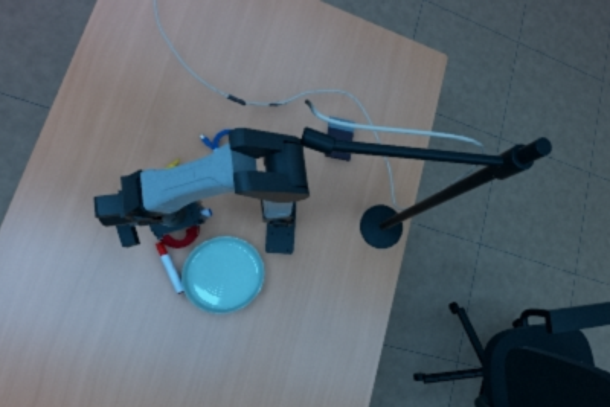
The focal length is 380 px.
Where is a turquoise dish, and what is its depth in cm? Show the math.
Pixel: (211, 265)
Edge pixels: (193, 304), (251, 246)
Size in the image = sqrt((251 - 193)**2 + (304 - 246)**2) = 82 px
Actual size ~ 18.5 cm
Depth = focal length * actual size / size in the image = 380 * 18.5 / 82 = 85.7 cm
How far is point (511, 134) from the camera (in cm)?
205.7
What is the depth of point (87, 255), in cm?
83.8
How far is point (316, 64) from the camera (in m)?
1.026
